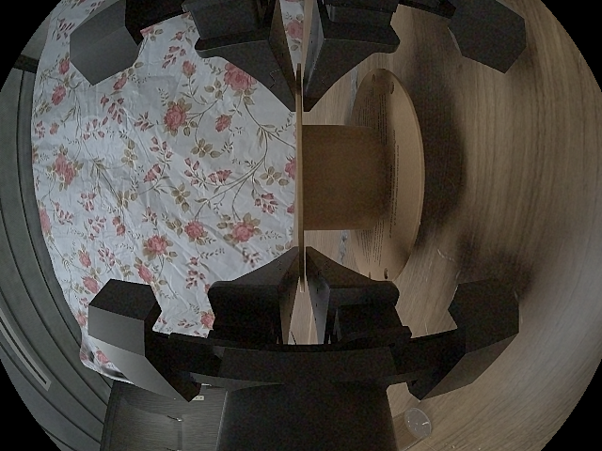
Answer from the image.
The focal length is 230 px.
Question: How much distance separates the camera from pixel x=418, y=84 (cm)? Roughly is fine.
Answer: Approx. 16 centimeters.

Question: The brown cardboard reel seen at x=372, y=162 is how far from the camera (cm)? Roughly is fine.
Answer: Approx. 15 centimeters.

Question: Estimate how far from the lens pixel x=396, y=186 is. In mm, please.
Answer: Approx. 135 millimeters.

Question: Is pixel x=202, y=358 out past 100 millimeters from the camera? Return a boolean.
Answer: False

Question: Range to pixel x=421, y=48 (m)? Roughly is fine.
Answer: Approx. 0.14 meters.

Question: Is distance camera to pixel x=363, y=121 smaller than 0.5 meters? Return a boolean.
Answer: True

